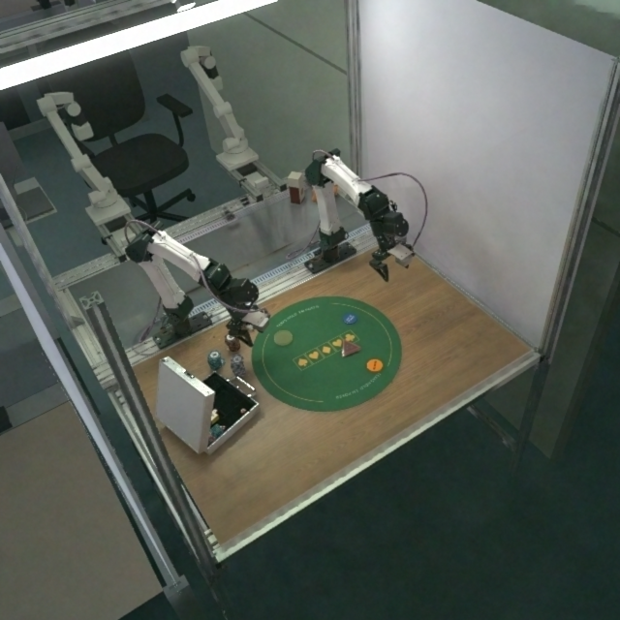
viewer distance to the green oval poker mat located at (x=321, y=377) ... 2.0 meters
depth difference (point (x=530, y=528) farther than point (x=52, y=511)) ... 0.6 meters
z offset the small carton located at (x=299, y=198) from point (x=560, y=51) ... 1.1 meters
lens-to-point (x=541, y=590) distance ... 2.3 meters
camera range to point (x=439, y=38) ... 1.9 meters
